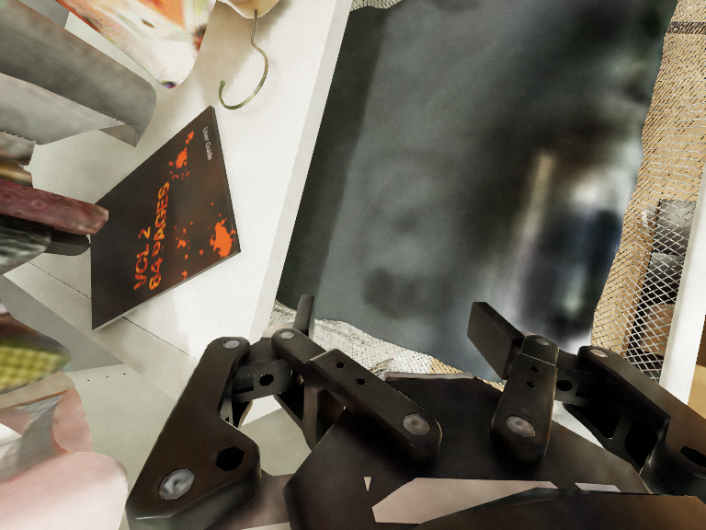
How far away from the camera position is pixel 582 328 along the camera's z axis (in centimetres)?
21.9

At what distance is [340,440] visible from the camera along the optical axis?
7.0cm

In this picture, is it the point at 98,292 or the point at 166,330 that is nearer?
the point at 166,330

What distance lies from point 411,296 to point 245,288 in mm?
148

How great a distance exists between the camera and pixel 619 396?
0.10 m

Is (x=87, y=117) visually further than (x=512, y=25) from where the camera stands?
No

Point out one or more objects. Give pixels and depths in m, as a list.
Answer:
- grey shirt [9,145]: 0.200 m
- dark red shirt [71,213]: 0.187 m
- wire basket drawer [693,298]: 0.158 m
- wooden hanger [250,5]: 0.233 m

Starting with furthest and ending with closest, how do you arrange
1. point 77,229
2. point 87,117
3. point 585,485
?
point 87,117 → point 77,229 → point 585,485

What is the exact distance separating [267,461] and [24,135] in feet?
1.70

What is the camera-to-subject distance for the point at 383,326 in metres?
0.29

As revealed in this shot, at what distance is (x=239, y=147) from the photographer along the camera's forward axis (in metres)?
0.25

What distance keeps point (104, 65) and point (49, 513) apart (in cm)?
31.0

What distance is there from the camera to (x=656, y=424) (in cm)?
8.3

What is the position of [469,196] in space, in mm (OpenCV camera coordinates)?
(108, -64, 267)

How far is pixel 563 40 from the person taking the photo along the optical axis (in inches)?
9.64

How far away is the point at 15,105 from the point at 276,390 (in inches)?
10.47

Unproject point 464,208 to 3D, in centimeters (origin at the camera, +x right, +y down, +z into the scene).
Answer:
(10.5, -5.3, 27.1)

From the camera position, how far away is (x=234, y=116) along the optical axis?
0.26 m
